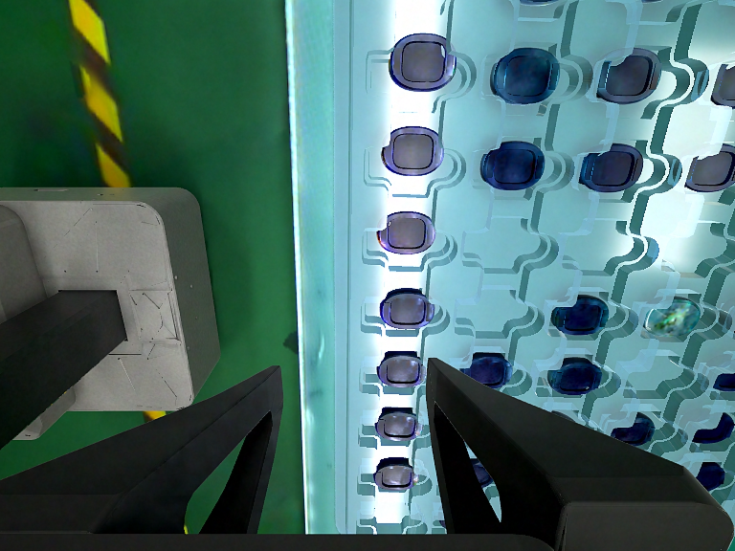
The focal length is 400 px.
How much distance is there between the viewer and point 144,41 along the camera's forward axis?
900 mm

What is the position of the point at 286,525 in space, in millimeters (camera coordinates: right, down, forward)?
(-288, 892, 1429)

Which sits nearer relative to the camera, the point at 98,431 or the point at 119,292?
the point at 119,292

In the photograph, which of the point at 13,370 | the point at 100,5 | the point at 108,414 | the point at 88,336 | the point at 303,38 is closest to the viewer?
the point at 303,38

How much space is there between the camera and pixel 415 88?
0.617ft

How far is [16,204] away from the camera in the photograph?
2.560 feet

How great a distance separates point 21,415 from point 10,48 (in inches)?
32.68

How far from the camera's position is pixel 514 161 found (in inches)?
7.93

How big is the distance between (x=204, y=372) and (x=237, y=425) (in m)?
1.012

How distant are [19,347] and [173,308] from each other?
10.65 inches

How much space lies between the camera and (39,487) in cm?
5.0

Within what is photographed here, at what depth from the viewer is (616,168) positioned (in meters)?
0.203

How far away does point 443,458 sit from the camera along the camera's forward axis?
0.333 feet

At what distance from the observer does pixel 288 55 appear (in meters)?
0.193

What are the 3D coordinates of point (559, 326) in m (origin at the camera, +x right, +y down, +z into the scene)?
(0.111, 0.030, 0.231)

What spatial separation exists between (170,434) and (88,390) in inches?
42.89

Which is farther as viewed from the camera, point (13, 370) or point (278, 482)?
point (278, 482)
